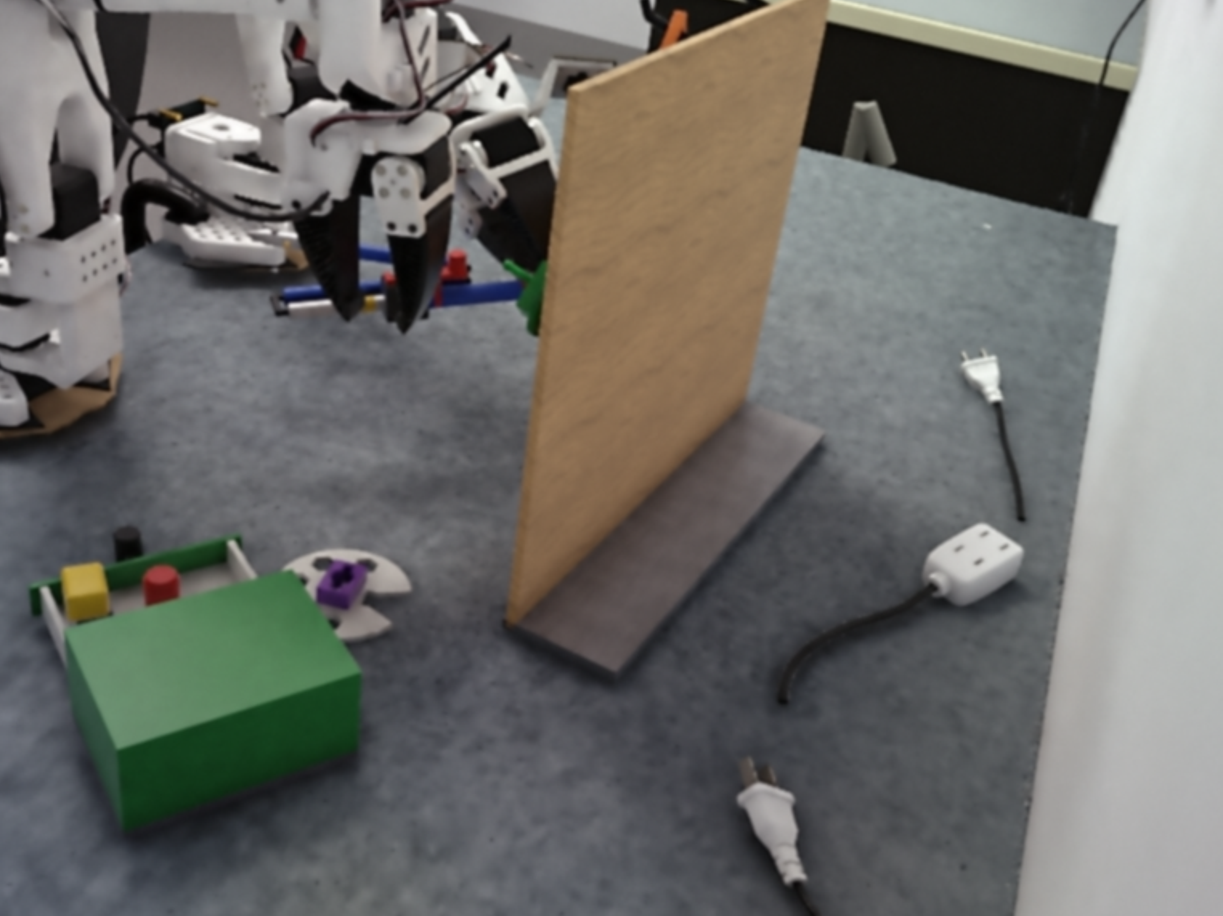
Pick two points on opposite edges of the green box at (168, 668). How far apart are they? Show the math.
True size ~ 10.1 cm
Endpoints: (70, 708), (320, 609)
Size in the image = sqrt((320 - 70)**2 + (708 - 609)**2) = 269 px
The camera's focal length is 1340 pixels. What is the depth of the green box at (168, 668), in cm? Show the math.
Distance = focal length * true size / size in the image = 1340 * 10.1 / 269 = 50.3 cm
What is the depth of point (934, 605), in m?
0.677
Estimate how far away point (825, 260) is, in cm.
103.4
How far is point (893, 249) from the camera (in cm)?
107.1
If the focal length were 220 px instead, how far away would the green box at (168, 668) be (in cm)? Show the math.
Distance = focal length * true size / size in the image = 220 * 10.1 / 269 = 8.3 cm
